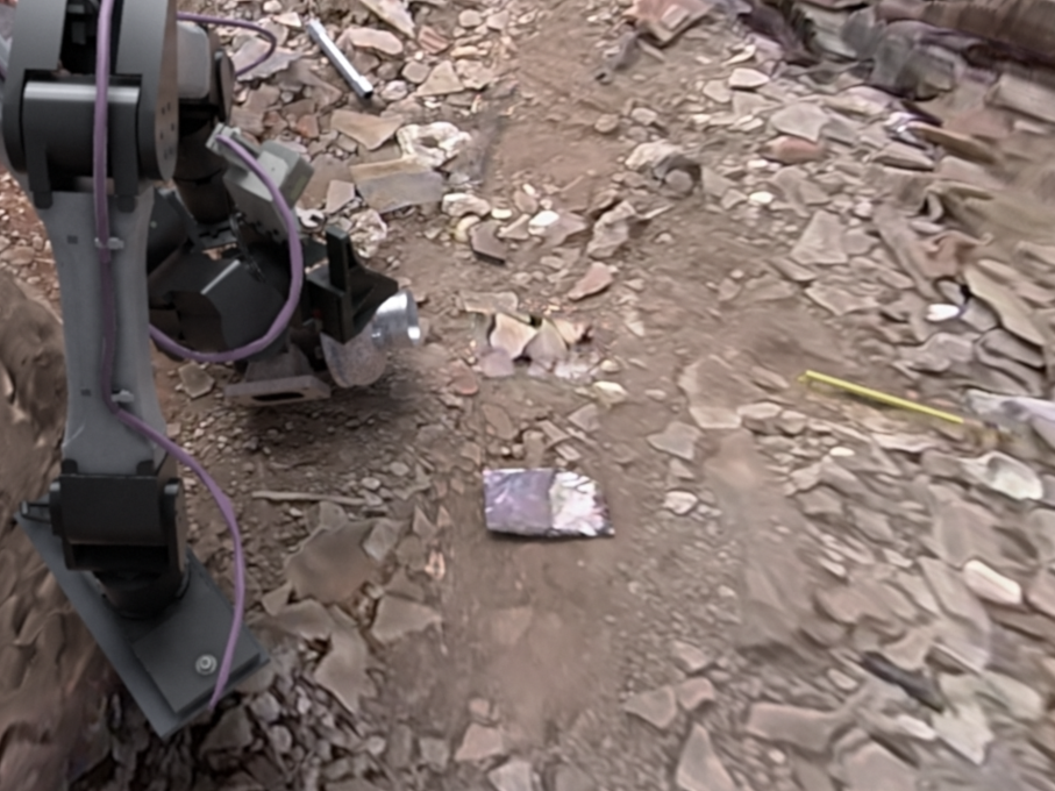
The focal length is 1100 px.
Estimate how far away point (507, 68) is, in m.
1.327
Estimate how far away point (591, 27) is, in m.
1.355
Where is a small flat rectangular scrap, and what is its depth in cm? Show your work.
Location: (521, 496)
Opposite edges: (485, 504), (607, 500)
Apparent size = sqrt((607 - 485)^2 + (504 - 500)^2) = 122 px
Actual size ≈ 11.7 cm
Distance = focal length * actual size / apparent size = 1100 * 11.7 / 122 = 105.5 cm
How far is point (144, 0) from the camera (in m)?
0.676
